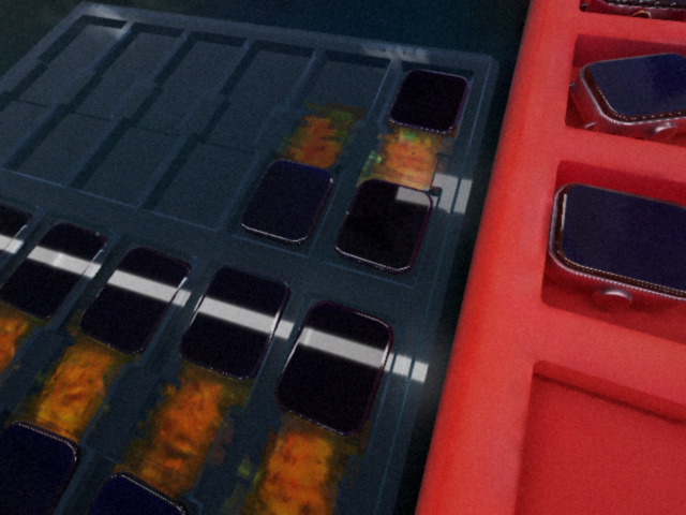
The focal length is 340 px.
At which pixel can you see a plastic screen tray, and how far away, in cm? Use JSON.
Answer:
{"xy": [162, 176], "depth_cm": 15.5}

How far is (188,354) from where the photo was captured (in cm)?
12.1

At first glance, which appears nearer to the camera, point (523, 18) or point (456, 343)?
point (456, 343)

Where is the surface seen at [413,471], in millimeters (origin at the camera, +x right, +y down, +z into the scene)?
(22, 67, 105)

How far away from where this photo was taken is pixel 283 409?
111 mm

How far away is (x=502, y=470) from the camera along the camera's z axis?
0.263 feet

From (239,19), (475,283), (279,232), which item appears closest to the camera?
(475,283)

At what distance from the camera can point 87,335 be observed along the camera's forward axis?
0.419 ft

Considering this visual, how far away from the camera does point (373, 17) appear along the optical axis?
0.205m

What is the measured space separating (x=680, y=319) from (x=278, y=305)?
0.131m

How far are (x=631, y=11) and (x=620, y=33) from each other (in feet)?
0.090

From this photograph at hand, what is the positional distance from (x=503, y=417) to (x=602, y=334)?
0.036 metres

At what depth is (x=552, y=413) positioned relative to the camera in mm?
97

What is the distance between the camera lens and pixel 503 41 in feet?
0.608

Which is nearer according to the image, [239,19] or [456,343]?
[456,343]

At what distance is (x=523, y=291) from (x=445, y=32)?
0.168m

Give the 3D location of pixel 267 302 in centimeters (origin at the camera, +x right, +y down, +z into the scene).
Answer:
(-2.8, 1.7, 12.7)

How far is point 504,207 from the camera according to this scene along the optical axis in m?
0.110
